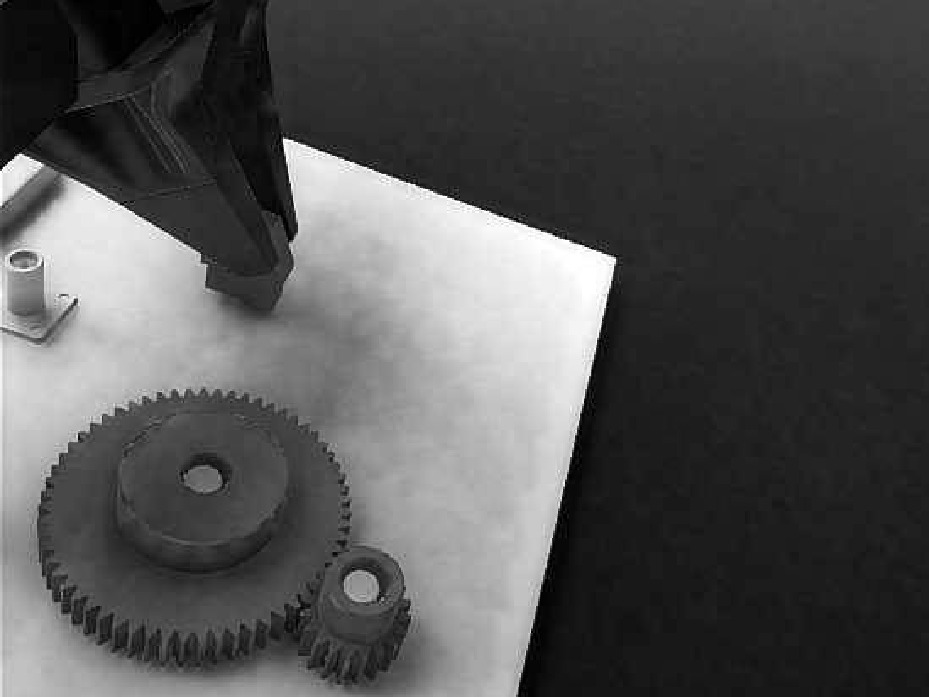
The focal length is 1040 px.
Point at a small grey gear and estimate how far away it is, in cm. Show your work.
Location: (361, 631)
Edges: (334, 673), (375, 549)
Apparent size = sqrt((375 - 334)**2 + (673 - 549)**2) = 131 px
Actual size ~ 2.6 cm
Depth = focal length * actual size / apparent size = 1040 * 2.6 / 131 = 20.6 cm
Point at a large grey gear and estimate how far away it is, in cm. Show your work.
Location: (131, 528)
Edges: (37, 527), (350, 527)
Apparent size = 350 - 37 = 313 px
Actual size ~ 6.2 cm
Depth = focal length * actual size / apparent size = 1040 * 6.2 / 313 = 20.6 cm
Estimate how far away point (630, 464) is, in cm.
28.5
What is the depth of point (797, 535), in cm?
28.3
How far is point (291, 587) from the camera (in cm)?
21.0
